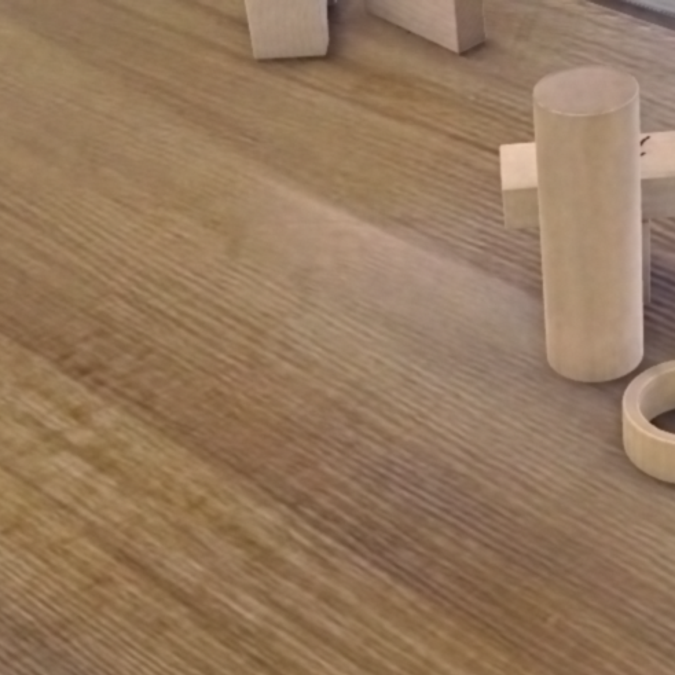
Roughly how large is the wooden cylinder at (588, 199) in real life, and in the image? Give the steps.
Physical span ≈ 9.6 cm
Opposite edges: (584, 64), (594, 381)
Apparent span = √((594 - 584)² + (381 - 64)²) = 317 px
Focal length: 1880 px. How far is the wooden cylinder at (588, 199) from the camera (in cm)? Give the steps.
Distance from the camera = focal length × physical span / apparent span = 1880 × 9.6 / 317 = 56.9 cm
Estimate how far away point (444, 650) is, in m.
0.494
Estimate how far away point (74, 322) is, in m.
0.626
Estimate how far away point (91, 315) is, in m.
0.628
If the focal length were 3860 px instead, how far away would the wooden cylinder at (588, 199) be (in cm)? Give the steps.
Distance from the camera = focal length × physical span / apparent span = 3860 × 9.6 / 317 = 116.9 cm
